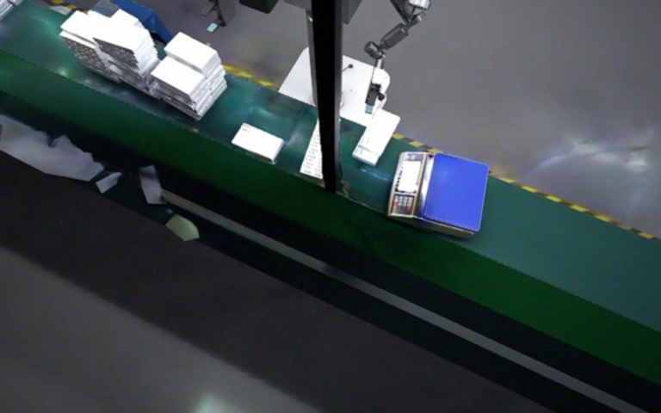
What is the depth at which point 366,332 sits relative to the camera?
7.261ft

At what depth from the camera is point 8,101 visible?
1.89 metres

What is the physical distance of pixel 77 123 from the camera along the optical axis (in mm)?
1840

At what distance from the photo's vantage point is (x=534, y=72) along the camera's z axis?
2809 millimetres

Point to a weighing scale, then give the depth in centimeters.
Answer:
(404, 194), 163.7 centimeters

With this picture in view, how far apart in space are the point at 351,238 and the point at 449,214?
38.9 cm

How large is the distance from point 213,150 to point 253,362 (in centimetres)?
113.7

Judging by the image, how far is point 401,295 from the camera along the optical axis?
61.33 inches

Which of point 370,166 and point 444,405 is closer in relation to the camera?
point 370,166

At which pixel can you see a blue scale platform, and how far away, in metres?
[450, 197], 1.586 metres

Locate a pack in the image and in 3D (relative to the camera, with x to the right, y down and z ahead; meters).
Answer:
(373, 132), at (0.184, -0.315, 1.739)

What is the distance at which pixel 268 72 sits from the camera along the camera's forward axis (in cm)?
282.8

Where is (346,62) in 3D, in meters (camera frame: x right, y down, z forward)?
(0.090, -0.819, 2.334)

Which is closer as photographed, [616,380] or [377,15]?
[616,380]

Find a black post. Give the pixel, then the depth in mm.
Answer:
[323,55], 949 mm

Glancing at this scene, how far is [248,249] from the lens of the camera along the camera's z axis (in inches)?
64.07

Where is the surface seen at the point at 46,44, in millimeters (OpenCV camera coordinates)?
(-1379, -789, 1999)

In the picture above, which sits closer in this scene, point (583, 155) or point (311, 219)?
point (311, 219)

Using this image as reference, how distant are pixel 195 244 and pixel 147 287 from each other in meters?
0.35

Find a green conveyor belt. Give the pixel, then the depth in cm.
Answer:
(373,225), 165.7 cm

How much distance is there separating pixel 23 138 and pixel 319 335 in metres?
1.67

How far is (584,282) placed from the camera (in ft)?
5.14
